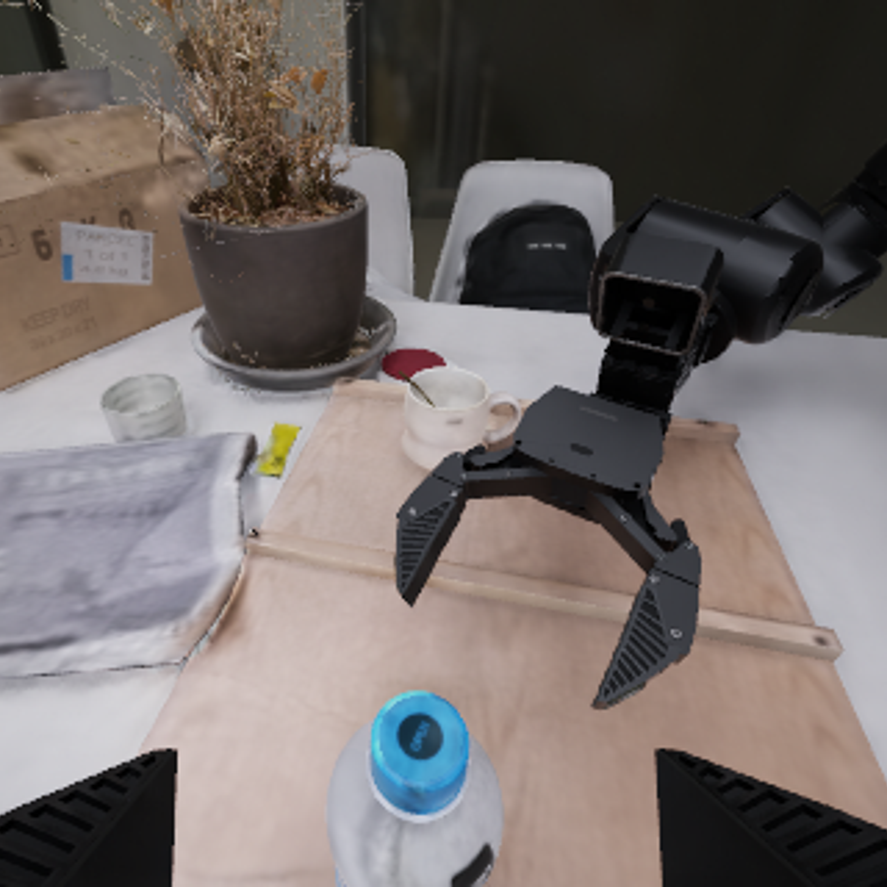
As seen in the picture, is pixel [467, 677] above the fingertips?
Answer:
Yes.
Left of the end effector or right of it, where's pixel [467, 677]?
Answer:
Right, as far as I can tell.
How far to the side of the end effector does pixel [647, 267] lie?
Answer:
117 millimeters right to line up with pixel [647, 267].
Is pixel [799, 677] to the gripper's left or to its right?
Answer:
Pixel [799, 677]? right.
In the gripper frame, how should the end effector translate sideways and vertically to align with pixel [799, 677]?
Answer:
Shift 295 millimeters right and 63 millimeters down.
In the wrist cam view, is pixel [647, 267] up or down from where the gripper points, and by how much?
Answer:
About 169 millimeters up.
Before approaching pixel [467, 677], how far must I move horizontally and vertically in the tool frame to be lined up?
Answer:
It's 56 millimeters right and 63 millimeters down in the gripper's frame.
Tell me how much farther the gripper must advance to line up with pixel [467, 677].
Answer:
293 millimeters in the pointing direction.
